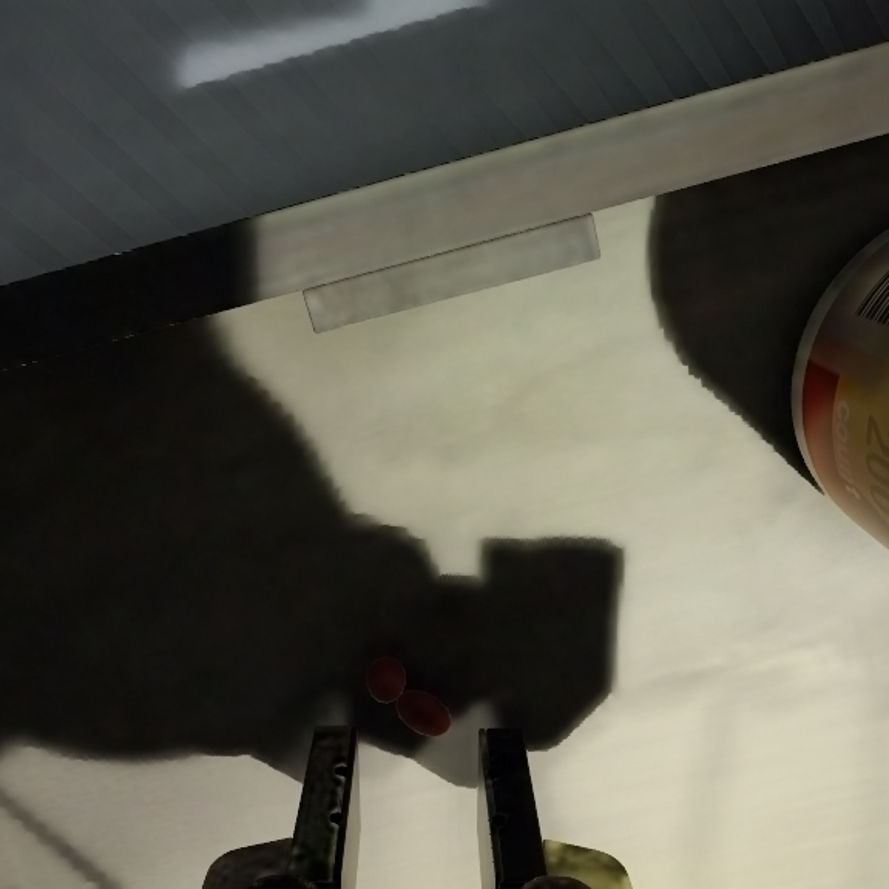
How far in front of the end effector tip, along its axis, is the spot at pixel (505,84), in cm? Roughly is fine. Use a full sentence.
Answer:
In the gripper's forward direction, the gap from the tips to the spot at pixel (505,84) measures 1 cm.
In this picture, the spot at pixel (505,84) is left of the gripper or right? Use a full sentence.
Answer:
To center on the spot at pixel (505,84), the arm must translate right.
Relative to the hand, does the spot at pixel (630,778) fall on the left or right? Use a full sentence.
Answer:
In the photo, the spot at pixel (630,778) is found to the right of the gripper.
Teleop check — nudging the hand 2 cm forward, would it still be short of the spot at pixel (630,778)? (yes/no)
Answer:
No.
